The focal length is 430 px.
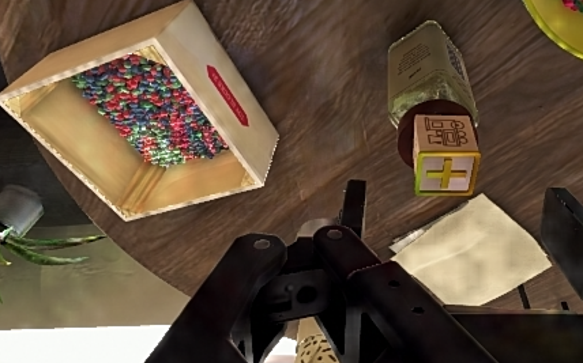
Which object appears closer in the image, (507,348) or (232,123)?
(507,348)

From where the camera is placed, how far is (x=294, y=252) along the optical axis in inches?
4.81

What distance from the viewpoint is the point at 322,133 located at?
14.70 inches

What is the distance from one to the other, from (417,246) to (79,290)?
40.89 inches

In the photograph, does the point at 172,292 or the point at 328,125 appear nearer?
the point at 328,125

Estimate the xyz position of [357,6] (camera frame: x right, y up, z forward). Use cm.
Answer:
(4.6, 12.3, 28.6)

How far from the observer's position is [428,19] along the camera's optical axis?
28.2 cm

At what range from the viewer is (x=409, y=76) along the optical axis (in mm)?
252

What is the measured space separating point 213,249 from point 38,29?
27.2 centimetres

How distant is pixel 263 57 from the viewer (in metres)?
0.33

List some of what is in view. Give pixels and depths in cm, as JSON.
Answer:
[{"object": "wooden letter block", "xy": [447, 139], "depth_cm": 19.8}, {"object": "light wooden box", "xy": [55, 105], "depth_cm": 35.5}]

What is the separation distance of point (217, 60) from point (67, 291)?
1.11 metres

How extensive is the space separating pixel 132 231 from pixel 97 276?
82.6 centimetres

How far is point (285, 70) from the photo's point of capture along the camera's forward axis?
0.33m

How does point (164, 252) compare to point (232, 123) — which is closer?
point (232, 123)

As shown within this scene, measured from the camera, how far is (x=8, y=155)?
117.6 cm

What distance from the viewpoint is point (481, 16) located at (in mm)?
273

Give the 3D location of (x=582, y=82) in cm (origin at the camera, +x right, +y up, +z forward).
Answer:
(22.1, 7.5, 29.2)
